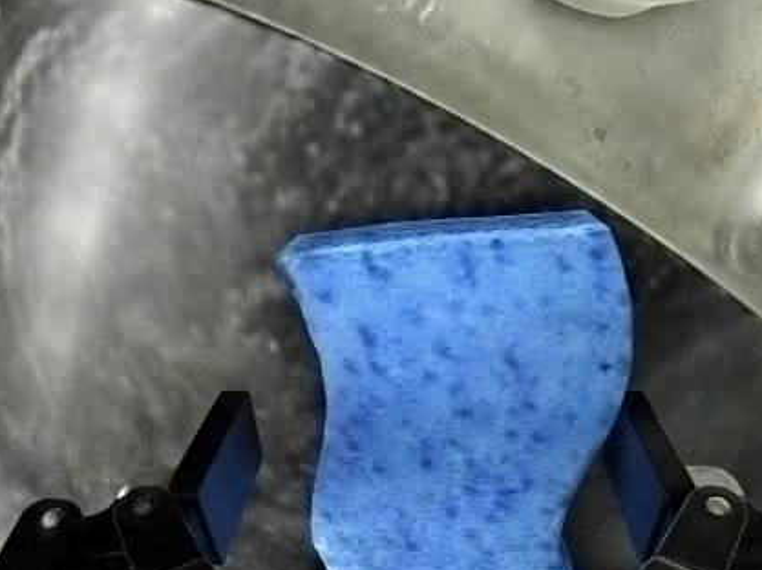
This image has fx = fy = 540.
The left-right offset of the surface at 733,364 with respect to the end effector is 90mm to the right.
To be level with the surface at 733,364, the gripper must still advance 7mm.
